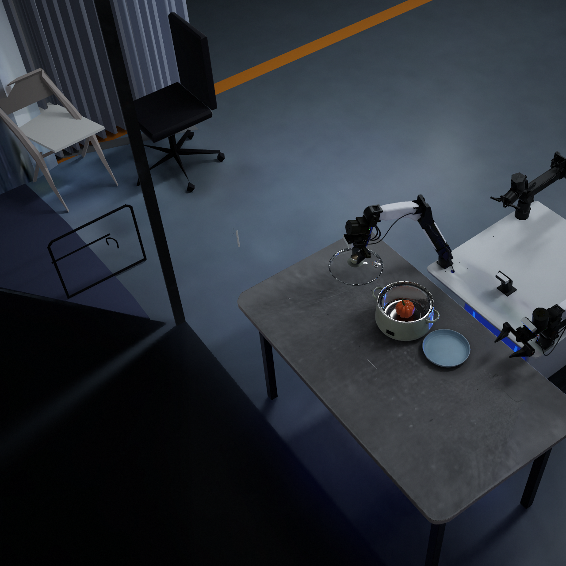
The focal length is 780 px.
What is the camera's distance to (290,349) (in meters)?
3.343

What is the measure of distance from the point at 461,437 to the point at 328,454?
3.253 feet

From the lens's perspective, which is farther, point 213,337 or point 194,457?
point 213,337

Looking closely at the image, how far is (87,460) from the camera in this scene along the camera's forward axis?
12.804ft

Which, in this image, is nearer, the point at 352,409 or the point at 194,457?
the point at 352,409

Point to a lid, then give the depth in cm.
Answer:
(368, 272), 337.7 cm

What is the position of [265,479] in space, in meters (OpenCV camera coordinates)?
(-0.086, 0.944, 3.770)

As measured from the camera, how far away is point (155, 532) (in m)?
3.618

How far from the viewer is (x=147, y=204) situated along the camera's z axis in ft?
12.484

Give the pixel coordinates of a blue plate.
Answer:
[446, 350]

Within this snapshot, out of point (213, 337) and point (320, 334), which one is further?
point (213, 337)

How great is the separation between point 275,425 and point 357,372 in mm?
887

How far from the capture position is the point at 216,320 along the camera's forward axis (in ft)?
14.699

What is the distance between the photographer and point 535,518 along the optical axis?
11.645 ft

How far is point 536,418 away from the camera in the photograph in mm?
3033

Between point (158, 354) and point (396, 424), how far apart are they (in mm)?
1714

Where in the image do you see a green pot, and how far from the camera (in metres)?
(391,295), 3.403 metres

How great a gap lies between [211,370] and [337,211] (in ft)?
4.729

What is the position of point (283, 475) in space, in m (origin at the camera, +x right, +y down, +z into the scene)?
(0.003, 0.927, 3.778)

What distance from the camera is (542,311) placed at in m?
3.073
